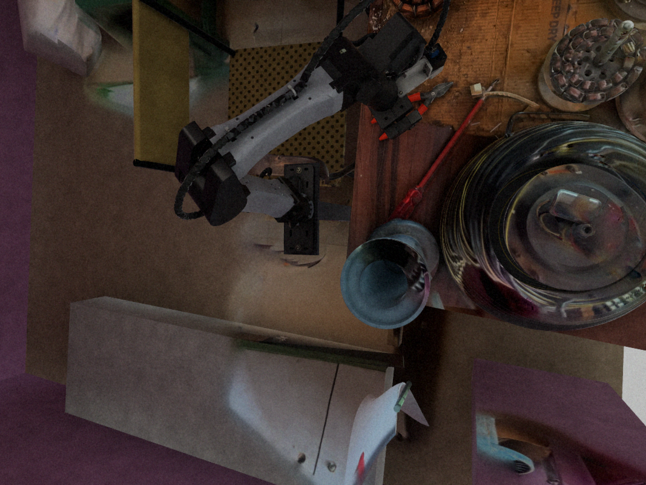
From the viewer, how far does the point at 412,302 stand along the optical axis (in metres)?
0.68

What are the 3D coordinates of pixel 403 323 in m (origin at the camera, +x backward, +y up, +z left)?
(-0.679, -0.132, -0.131)

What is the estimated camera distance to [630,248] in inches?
25.85

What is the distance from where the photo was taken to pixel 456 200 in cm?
76.1

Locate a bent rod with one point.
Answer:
(556, 114)

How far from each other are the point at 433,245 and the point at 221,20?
161.3 centimetres

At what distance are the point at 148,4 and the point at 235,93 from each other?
1.347ft

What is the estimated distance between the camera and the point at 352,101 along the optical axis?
1.918 ft

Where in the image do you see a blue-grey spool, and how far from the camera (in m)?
(402, 273), 0.861 m

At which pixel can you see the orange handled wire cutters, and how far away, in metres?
(436, 91), 0.832 metres

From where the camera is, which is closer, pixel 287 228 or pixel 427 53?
pixel 427 53

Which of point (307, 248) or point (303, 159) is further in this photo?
point (303, 159)

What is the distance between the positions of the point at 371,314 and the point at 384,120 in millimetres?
333

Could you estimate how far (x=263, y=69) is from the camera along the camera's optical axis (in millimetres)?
1456

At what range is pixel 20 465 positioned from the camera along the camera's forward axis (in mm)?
1603

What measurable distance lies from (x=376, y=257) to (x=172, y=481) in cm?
144.6

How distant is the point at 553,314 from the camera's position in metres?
0.69

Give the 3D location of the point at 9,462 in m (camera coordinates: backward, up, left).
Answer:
(-1.615, -0.870, 1.242)

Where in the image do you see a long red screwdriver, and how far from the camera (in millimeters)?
(405, 205), 844 millimeters

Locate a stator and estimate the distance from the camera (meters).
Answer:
(569, 76), 0.684 meters

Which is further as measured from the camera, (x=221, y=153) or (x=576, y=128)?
(x=576, y=128)

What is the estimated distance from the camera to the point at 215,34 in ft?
6.08
